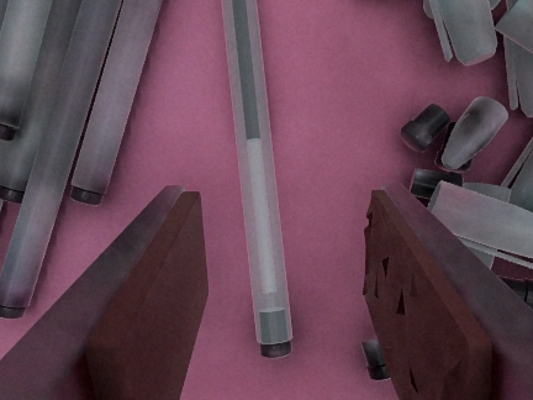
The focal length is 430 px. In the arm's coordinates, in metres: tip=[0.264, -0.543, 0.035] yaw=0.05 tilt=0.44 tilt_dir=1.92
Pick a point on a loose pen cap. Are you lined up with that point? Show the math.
Loose pen cap: at (511, 221)
Spot straight below the gripper: (301, 239)
Gap right in the image: about 0.047 m
Gap up in the image: about 0.004 m
Image right, in the arm's axes = (cos(yaw), sin(yaw)) = (cos(0.05), sin(0.05)) = (0.999, 0.050)
Image up, in the arm's axes = (-sin(yaw), cos(yaw)) = (-0.050, 0.999)
Move = gap right * image right + gap up * image up = 0.047 * (0.999, 0.050) + 0.004 * (-0.050, 0.999) = (0.047, 0.006) m
New position = tip + move = (0.264, -0.543) + (0.047, 0.006) = (0.311, -0.537) m
Length of the move = sqrt(0.047^2 + 0.006^2) = 0.047 m
Lined up (within 0.02 m)? 0.047 >= 0.02, so no
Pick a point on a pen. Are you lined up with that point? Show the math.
Pen: at (128, 72)
Spot straight below the gripper: (301, 239)
Gap right in the image: about -0.046 m
Gap up in the image: about 0.045 m
Image right, in the arm's axes = (cos(yaw), sin(yaw)) = (cos(0.05), sin(0.05)) = (0.999, 0.050)
Image up, in the arm's axes = (-sin(yaw), cos(yaw)) = (-0.050, 0.999)
Move = gap right * image right + gap up * image up = -0.046 * (0.999, 0.050) + 0.045 * (-0.050, 0.999) = (-0.048, 0.043) m
New position = tip + move = (0.264, -0.543) + (-0.048, 0.043) = (0.216, -0.500) m
Length of the move = sqrt((-0.048)^2 + 0.043^2) = 0.064 m
Lined up (within 0.02 m)? 0.064 >= 0.02, so no
